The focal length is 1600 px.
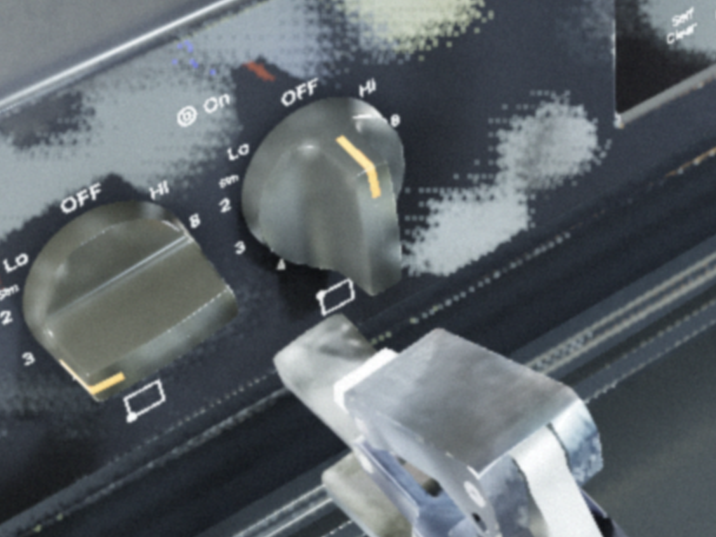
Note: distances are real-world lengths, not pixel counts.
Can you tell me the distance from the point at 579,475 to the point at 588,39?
255mm

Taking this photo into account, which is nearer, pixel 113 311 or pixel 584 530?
pixel 584 530

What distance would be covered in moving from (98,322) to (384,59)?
0.118 metres

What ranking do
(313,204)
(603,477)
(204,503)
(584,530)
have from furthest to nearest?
(603,477)
(204,503)
(313,204)
(584,530)

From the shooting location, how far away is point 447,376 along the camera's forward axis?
1.067ft

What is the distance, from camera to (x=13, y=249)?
17.49 inches

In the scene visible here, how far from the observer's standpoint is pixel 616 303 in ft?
2.354

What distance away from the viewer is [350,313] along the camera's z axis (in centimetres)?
53.8

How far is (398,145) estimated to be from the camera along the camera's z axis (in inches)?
19.42

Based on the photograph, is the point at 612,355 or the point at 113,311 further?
the point at 612,355

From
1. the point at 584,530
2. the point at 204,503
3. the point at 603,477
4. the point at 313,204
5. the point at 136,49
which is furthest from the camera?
the point at 603,477

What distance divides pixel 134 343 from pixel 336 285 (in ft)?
0.335

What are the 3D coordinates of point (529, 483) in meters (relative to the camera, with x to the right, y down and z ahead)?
(0.032, 0.040, 0.298)

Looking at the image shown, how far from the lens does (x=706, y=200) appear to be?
0.703m

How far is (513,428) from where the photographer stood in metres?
0.298

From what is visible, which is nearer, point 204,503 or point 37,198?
point 37,198

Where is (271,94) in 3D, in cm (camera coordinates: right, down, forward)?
(-2.5, -5.1, 46.8)

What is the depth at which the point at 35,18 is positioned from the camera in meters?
0.438

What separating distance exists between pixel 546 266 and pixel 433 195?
5.36 inches

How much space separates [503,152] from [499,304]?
12.9cm

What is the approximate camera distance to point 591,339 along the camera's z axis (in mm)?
711

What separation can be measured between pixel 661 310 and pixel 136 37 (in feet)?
1.183

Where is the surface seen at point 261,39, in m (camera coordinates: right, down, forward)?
(-0.027, -0.065, 0.455)
